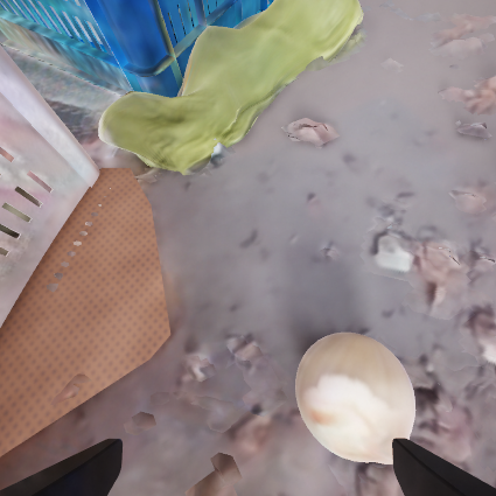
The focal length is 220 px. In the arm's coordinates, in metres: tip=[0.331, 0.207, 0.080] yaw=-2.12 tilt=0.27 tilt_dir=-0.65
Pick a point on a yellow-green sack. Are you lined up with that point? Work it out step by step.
Yellow-green sack: pixel (187, 124)
Where the gripper would land: (264, 384)
Error right in the picture ~ -0.096 m
Error up in the picture ~ 0.285 m
Picture right, in the arm's axes = (cos(yaw), sin(yaw)) = (cos(-2.12), sin(-2.12)) = (-0.522, -0.853)
Picture up, in the arm's axes = (-sin(yaw), cos(yaw)) = (0.853, -0.522)
Move = error right * picture right + error up * picture up = -0.096 * (-0.522, -0.853) + 0.285 * (0.853, -0.522) = (0.293, -0.067) m
Target = tip + move = (0.331, 0.207) + (0.293, -0.067) = (0.624, 0.140) m
Distance to move = sqrt(0.293**2 + (-0.067)**2) = 0.301 m
Lined up (within 0.02 m)? 0.301 >= 0.02, so no
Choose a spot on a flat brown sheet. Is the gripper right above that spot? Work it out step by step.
Flat brown sheet: pixel (92, 321)
Where the gripper would land: (264, 384)
Error right in the picture ~ -0.169 m
Error up in the picture ~ 0.056 m
Picture right, in the arm's axes = (cos(yaw), sin(yaw)) = (cos(-2.12), sin(-2.12)) = (-0.522, -0.853)
Picture up, in the arm's axes = (-sin(yaw), cos(yaw)) = (0.853, -0.522)
Move = error right * picture right + error up * picture up = -0.169 * (-0.522, -0.853) + 0.056 * (0.853, -0.522) = (0.136, 0.115) m
Target = tip + move = (0.331, 0.207) + (0.136, 0.115) = (0.467, 0.322) m
Distance to move = sqrt(0.136**2 + 0.115**2) = 0.178 m
Lined up (within 0.02 m)? 0.178 >= 0.02, so no
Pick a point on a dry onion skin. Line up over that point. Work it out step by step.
Dry onion skin: pixel (316, 137)
Where the gripper would land: (264, 384)
Error right in the picture ~ 0.066 m
Error up in the picture ~ 0.295 m
Picture right, in the arm's axes = (cos(yaw), sin(yaw)) = (cos(-2.12), sin(-2.12)) = (-0.522, -0.853)
Picture up, in the arm's axes = (-sin(yaw), cos(yaw)) = (0.853, -0.522)
Move = error right * picture right + error up * picture up = 0.066 * (-0.522, -0.853) + 0.295 * (0.853, -0.522) = (0.217, -0.210) m
Target = tip + move = (0.331, 0.207) + (0.217, -0.210) = (0.548, -0.003) m
Distance to move = sqrt(0.217**2 + (-0.210)**2) = 0.302 m
Lined up to begin with (within 0.02 m)? 0.302 >= 0.02, so no
